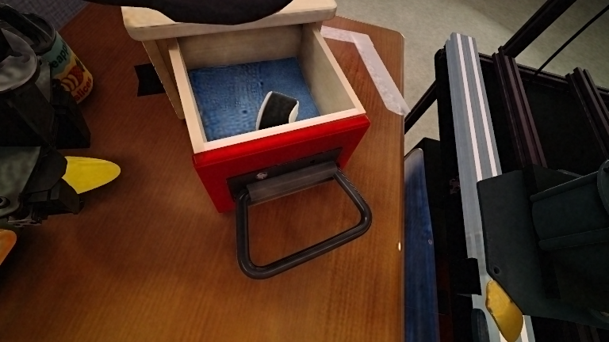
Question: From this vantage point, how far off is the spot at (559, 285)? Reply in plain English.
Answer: About 20.7 centimetres.

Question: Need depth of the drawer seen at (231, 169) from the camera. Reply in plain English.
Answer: 14.8 centimetres, roughly.

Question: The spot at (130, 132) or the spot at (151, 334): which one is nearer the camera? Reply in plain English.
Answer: The spot at (151, 334), it seems.

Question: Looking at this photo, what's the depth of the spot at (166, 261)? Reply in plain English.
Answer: That's 18.7 centimetres.

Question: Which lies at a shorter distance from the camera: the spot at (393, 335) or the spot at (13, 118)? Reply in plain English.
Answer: the spot at (13, 118)

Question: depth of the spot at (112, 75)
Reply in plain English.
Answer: Close to 25.4 centimetres.

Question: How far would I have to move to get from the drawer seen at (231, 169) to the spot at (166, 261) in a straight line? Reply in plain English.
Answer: Straight line: 10.0 centimetres.

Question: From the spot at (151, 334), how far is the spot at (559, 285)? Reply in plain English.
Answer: They're about 31.9 centimetres apart.

